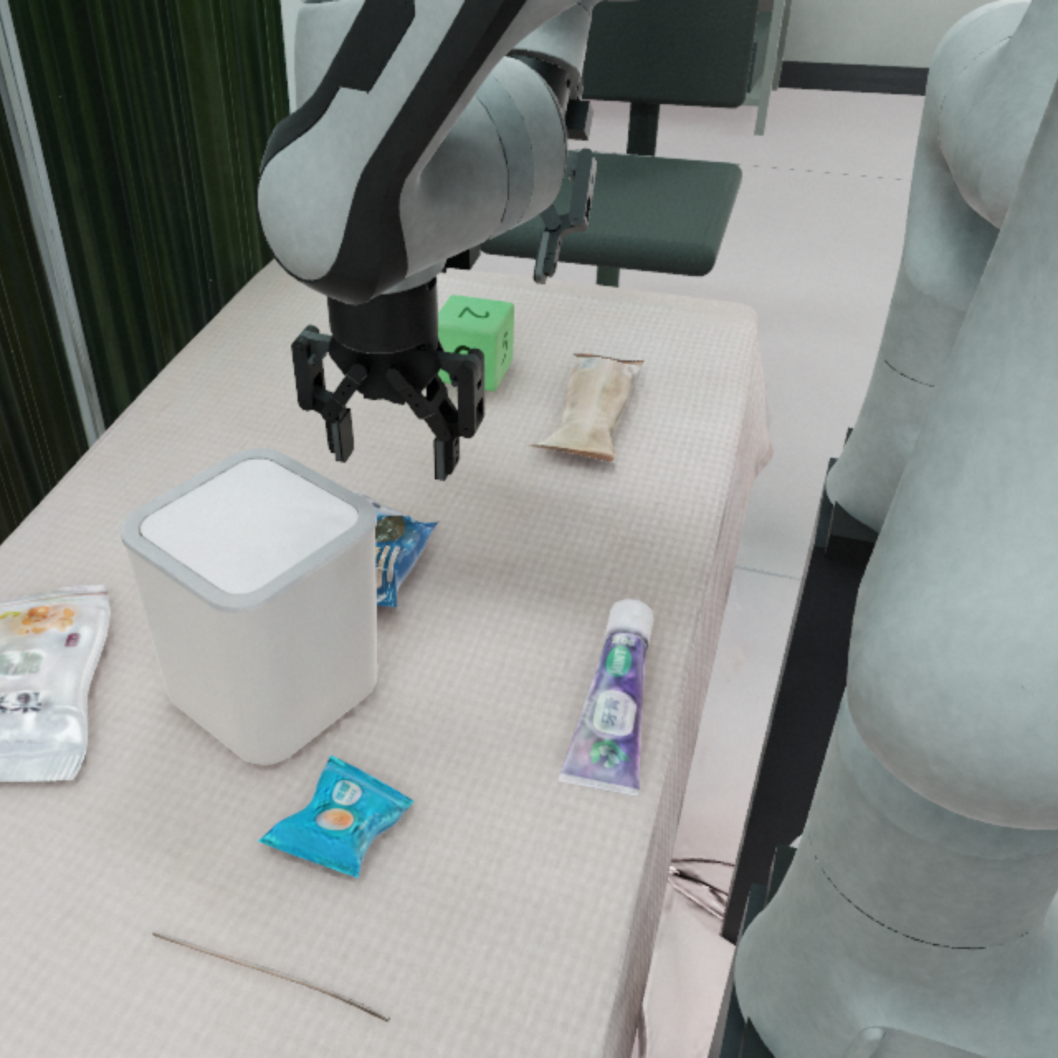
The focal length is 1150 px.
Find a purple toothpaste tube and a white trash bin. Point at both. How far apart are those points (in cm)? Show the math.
Purple toothpaste tube: pixel (614, 731), depth ≈ 81.9 cm
White trash bin: pixel (217, 552), depth ≈ 76.5 cm
Offset across the image ≈ 30.4 cm
Depth offset = 81.9 − 76.5 = 5.4 cm
Total distance = √(offset across the image² + depth offset²) = √(30.4² + 5.4²) = 30.9 cm
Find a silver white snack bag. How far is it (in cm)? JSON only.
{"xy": [27, 638], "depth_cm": 91.4}
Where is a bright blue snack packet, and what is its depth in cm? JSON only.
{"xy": [347, 812], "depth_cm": 76.1}
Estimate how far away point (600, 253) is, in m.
2.080
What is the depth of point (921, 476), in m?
0.394
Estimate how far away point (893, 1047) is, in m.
0.557
